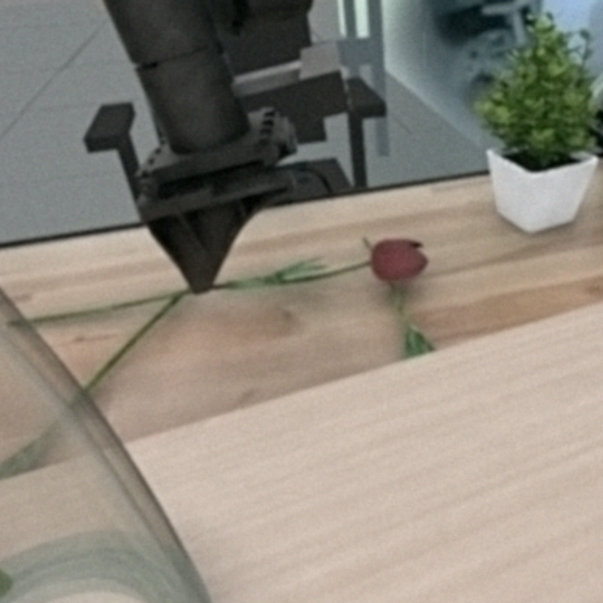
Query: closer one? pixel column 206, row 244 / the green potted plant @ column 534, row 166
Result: pixel column 206, row 244
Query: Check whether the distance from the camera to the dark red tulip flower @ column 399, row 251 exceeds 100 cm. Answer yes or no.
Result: no
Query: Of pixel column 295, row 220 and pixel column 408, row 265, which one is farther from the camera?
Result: pixel column 295, row 220
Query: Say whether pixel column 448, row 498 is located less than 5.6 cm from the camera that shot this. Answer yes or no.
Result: no
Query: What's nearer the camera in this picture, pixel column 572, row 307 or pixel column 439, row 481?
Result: pixel column 439, row 481
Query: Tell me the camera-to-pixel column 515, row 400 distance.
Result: around 14.5 cm
